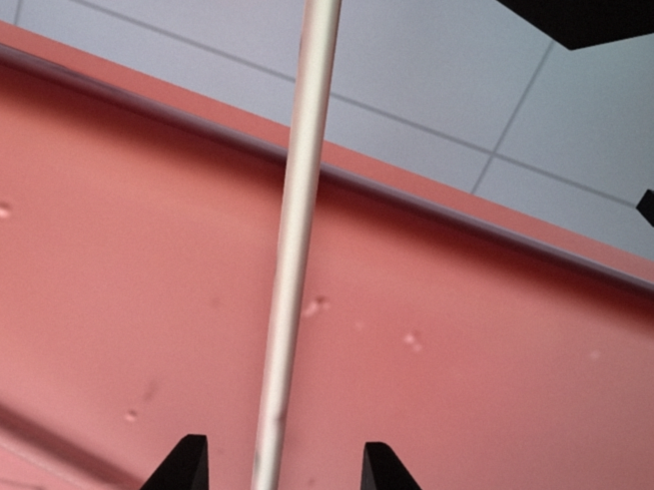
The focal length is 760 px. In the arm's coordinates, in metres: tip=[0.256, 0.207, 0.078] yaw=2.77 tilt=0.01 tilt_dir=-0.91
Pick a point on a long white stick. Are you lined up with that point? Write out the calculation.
Long white stick: at (316, 61)
Where the gripper would land: (290, 314)
Error right in the picture ≈ 0.003 m
Error up in the picture ≈ 0.048 m
Picture right, in the arm's axes = (cos(yaw), sin(yaw)) = (cos(2.77), sin(2.77)) = (-0.932, 0.363)
Picture up, in the arm's axes = (-sin(yaw), cos(yaw)) = (-0.363, -0.932)
Move = error right × picture right + error up × picture up = 0.003 × (-0.932, 0.363) + 0.048 × (-0.363, -0.932) = (-0.020, -0.044) m
Goal = tip + move = (0.256, 0.207) + (-0.020, -0.044) = (0.236, 0.163) m
Length of the move = √((-0.020)² + (-0.044)²) = 0.048 m
Lined up (within 0.02 m)? 0.048 ≥ 0.02, so no
